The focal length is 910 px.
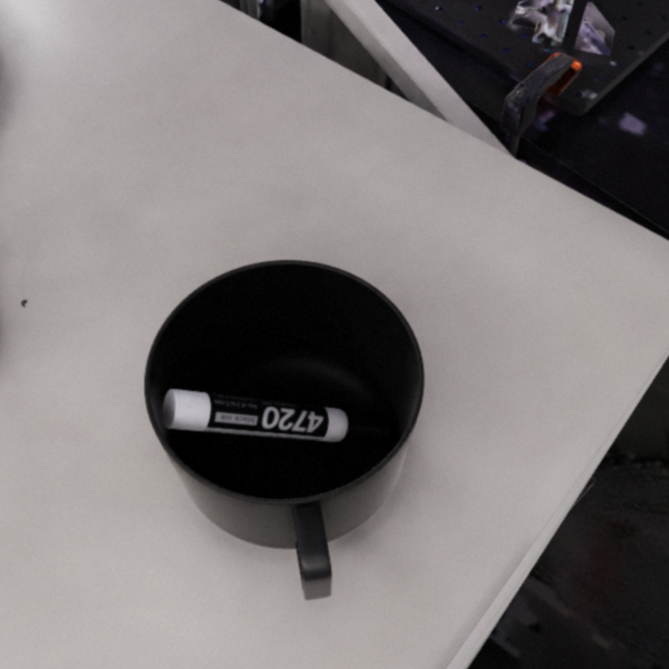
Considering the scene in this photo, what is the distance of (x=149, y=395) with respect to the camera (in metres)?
0.405

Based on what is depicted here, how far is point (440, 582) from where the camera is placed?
0.448 m

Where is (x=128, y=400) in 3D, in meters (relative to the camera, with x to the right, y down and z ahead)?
(-0.115, 0.037, 0.502)

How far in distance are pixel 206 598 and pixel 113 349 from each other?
158 mm

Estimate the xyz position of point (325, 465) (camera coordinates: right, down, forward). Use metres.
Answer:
(-0.005, 0.069, 0.477)

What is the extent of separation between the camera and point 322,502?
0.383m

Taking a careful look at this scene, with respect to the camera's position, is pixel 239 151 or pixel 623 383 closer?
pixel 623 383

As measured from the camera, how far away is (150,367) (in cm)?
41.2

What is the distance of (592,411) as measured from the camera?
0.500 meters

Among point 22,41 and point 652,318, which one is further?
point 22,41

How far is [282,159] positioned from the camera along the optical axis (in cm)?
59.6

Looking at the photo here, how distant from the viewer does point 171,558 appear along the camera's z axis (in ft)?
1.488

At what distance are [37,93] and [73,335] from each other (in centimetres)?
19.9

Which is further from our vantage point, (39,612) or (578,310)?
(578,310)

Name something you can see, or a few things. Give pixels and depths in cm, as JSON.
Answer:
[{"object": "whiteboard marker", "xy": [196, 419], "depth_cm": 41.7}]

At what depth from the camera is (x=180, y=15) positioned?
669 millimetres

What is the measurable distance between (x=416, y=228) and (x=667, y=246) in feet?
0.495

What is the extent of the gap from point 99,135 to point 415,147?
0.207 meters
